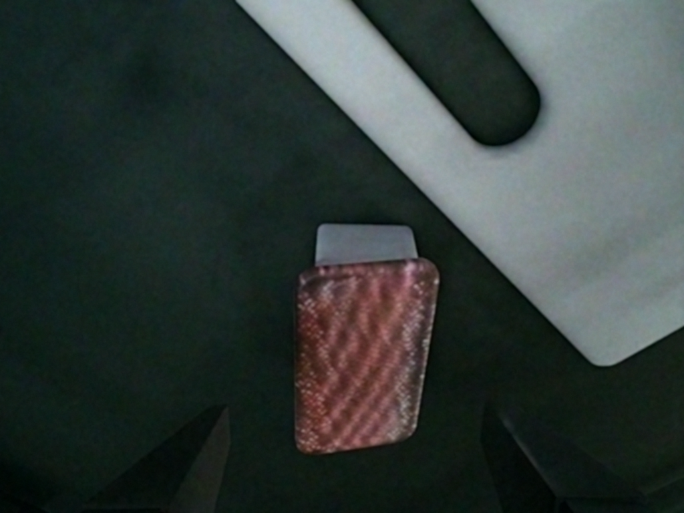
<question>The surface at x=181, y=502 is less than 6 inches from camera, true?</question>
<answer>yes</answer>
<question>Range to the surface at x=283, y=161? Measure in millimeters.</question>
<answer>171 millimeters</answer>
